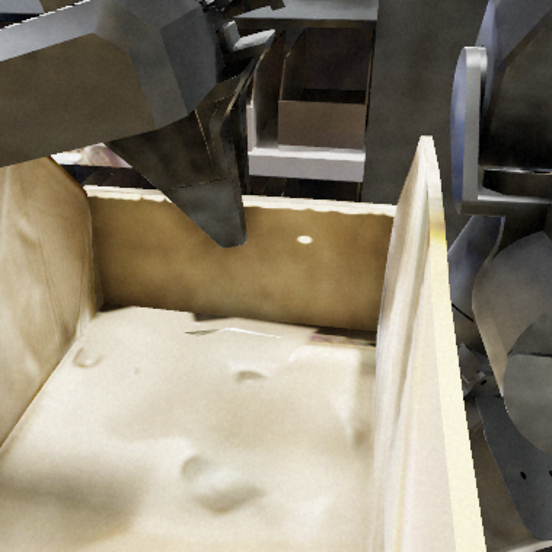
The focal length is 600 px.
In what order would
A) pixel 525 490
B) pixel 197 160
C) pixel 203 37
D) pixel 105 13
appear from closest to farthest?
1. pixel 105 13
2. pixel 203 37
3. pixel 197 160
4. pixel 525 490

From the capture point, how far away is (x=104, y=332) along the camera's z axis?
9.95 inches

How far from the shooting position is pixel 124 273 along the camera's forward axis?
259 millimetres

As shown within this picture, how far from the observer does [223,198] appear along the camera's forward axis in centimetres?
22.2

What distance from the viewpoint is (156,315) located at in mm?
263

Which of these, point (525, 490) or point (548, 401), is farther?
point (525, 490)

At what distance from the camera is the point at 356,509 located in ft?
0.596

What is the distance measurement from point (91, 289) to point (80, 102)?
0.465 ft

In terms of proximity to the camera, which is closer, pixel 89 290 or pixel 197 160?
pixel 197 160

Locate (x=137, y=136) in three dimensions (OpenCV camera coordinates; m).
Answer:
(-0.047, -0.048, 0.203)

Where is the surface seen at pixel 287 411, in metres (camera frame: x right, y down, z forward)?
(0.004, 0.048, 0.215)

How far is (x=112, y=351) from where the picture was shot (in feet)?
0.797

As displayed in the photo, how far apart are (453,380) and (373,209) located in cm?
14.8

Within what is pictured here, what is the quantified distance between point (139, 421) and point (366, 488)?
80mm

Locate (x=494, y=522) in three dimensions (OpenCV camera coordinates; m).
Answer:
(0.083, 0.094, 0.237)

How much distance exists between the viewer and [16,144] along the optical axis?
13.3 centimetres

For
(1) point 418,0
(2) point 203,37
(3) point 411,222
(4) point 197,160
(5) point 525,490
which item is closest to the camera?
(2) point 203,37

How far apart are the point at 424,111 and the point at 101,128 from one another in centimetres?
31.3

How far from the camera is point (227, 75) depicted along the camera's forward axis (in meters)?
0.180

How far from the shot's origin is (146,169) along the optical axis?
21.3 centimetres

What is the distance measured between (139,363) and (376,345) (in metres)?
0.096

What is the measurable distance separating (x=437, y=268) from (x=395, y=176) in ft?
1.075

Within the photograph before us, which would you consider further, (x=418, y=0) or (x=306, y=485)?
(x=418, y=0)
